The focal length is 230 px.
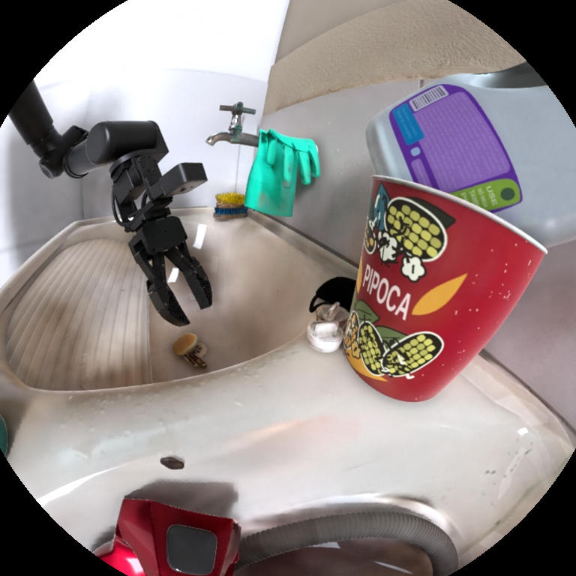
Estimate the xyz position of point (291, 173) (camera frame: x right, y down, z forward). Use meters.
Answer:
(0.006, -0.211, 0.383)

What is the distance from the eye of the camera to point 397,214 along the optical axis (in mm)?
121

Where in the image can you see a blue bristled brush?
(241, 211)

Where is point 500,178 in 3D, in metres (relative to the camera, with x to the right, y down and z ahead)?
(0.120, -0.062, 0.077)

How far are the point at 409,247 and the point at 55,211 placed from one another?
2.855 feet

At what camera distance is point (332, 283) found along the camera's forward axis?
0.330m

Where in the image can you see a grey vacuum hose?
[325,526]

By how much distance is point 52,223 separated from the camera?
1.369 feet

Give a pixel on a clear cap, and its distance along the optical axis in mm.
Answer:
(326, 336), 221 mm

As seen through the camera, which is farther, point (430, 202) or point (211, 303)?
point (211, 303)

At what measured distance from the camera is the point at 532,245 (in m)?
0.072

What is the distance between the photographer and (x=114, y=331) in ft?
0.863

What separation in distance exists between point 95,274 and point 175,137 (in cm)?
45.7

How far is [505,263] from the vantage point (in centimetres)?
8.3

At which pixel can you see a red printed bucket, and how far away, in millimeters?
(439, 248), 103 millimeters

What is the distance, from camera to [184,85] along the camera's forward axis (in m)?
0.431

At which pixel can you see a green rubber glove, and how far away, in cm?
[304, 148], 37.7 cm

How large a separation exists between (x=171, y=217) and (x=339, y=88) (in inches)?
15.67

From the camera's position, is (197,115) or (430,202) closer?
(430,202)

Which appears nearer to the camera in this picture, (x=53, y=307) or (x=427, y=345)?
(x=427, y=345)

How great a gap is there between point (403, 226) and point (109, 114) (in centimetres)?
78.2

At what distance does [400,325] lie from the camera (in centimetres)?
13.8
